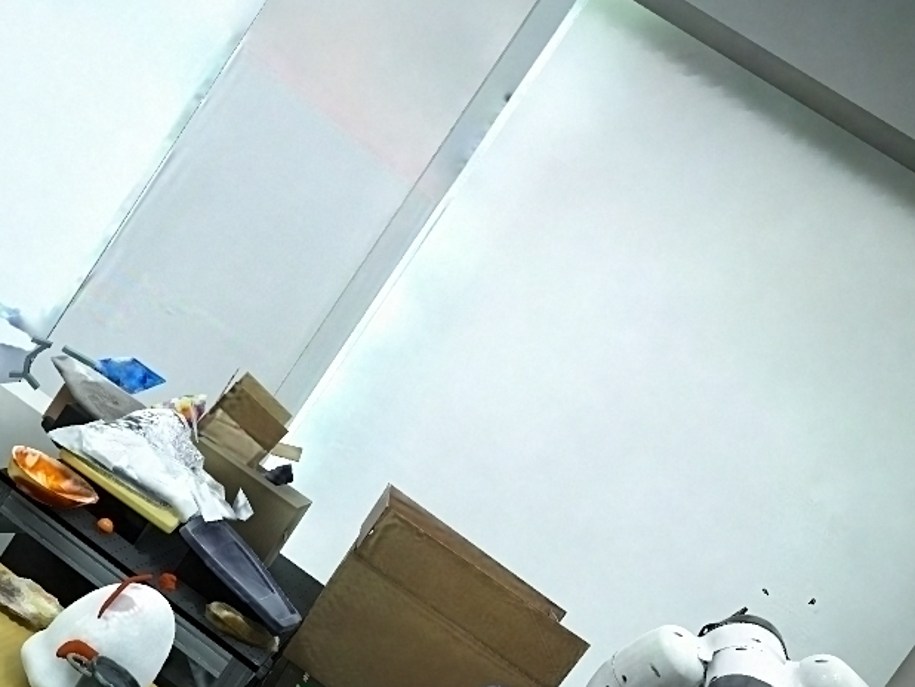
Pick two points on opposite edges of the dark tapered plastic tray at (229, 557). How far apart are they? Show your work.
Real span: about 28.9 cm
Edges: (191, 519), (298, 626)
Apparent span = sqrt((298 - 191)^2 + (626 - 519)^2) = 151 px
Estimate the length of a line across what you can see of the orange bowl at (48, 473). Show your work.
Real span: about 17.2 cm
Edges: (10, 461), (93, 503)
Apparent span = sqrt((93 - 10)^2 + (503 - 461)^2) = 93 px
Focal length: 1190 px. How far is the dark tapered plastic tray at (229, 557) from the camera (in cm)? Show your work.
Distance = focal length * real span / apparent span = 1190 * 28.9 / 151 = 227.8 cm
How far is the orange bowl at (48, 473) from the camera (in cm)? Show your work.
Distance = focal length * real span / apparent span = 1190 * 17.2 / 93 = 220.1 cm
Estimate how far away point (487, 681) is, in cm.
246.3
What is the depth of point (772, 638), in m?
1.71
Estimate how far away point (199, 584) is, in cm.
228.4
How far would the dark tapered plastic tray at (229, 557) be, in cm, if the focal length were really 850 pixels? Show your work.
Distance = focal length * real span / apparent span = 850 * 28.9 / 151 = 162.7 cm
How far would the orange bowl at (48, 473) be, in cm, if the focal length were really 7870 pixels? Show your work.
Distance = focal length * real span / apparent span = 7870 * 17.2 / 93 = 1455.5 cm
